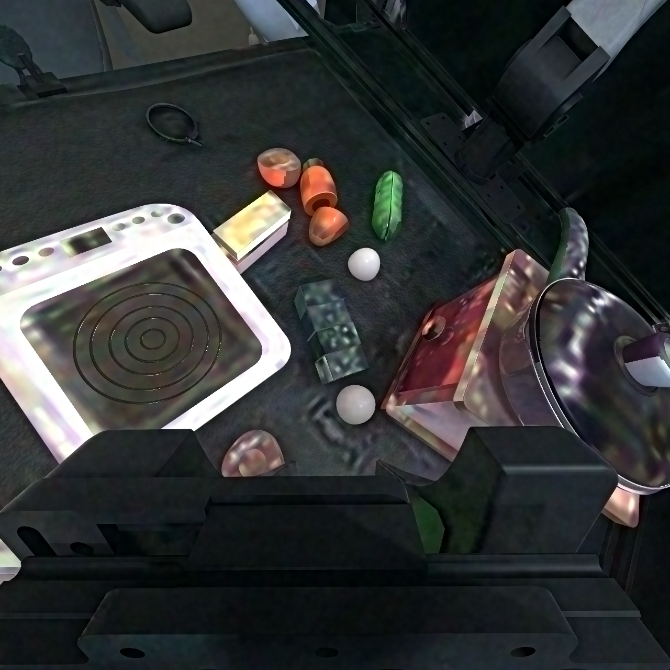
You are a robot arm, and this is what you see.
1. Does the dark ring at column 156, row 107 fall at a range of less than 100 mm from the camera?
no
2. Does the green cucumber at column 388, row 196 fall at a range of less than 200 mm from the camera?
no
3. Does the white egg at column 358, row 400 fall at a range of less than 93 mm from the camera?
no
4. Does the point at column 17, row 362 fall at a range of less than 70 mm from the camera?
no
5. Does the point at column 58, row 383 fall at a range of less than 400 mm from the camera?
yes
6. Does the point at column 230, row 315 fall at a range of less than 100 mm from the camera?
no
